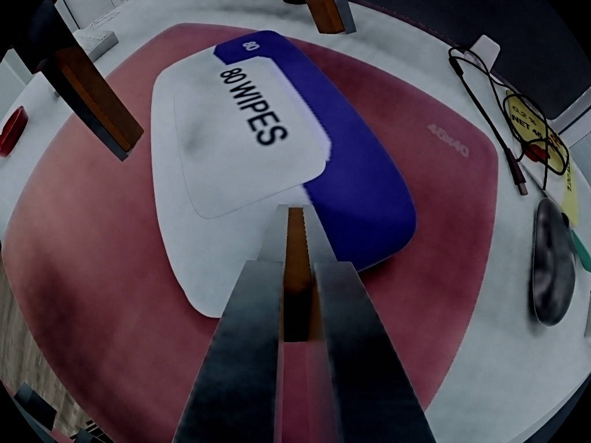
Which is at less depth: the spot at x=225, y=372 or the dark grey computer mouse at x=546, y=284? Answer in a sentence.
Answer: Of the dark grey computer mouse at x=546, y=284 and the spot at x=225, y=372, the one nearer the lens is the spot at x=225, y=372.
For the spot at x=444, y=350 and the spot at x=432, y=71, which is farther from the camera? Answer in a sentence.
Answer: Given the spot at x=444, y=350 and the spot at x=432, y=71, the farther one from the lens is the spot at x=432, y=71.
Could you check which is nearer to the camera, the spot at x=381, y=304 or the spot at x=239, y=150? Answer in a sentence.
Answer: Of the spot at x=381, y=304 and the spot at x=239, y=150, the camera is closer to the spot at x=239, y=150.
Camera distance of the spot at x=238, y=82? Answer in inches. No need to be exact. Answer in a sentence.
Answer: The depth of the spot at x=238, y=82 is 4 inches.
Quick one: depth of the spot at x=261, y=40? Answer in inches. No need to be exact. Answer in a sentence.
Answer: Looking through the camera, the spot at x=261, y=40 is about 5 inches away.
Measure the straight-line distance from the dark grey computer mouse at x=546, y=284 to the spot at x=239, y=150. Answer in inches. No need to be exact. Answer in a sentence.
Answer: Measured in 3D, the distance from the dark grey computer mouse at x=546, y=284 to the spot at x=239, y=150 is 9 inches.
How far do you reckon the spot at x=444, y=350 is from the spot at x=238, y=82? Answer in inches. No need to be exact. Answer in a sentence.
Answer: Measured in 3D, the distance from the spot at x=444, y=350 to the spot at x=238, y=82 is 8 inches.
